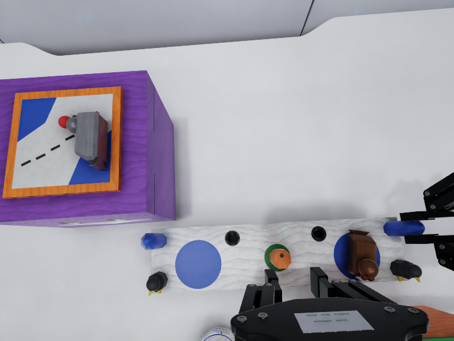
1. Is the walrus located on the left relative to the gripper in this image?
no
2. Give the two-axis move, ignoring depth, that centers the gripper on the spot at pixel <16, 311>. [inches] No need to be exact. Don't use digits.
left ten inches, then down three inches
3. Left or right: where is the penguin located at <398, 271> relative to the jaws?
right
4. I'm trying to aim at the spot at pixel <22, 47> — tell me the sideways and up/down shift. [inches] No need to be exact. Don't use digits.
left twelve inches, then up nine inches
5. If I'm the end effector, what's the offset to the spot at pixel <320, 3> from my fingertips, in inches? No need to be exact. Don't use digits.
right three inches, then up eleven inches, then forward six inches
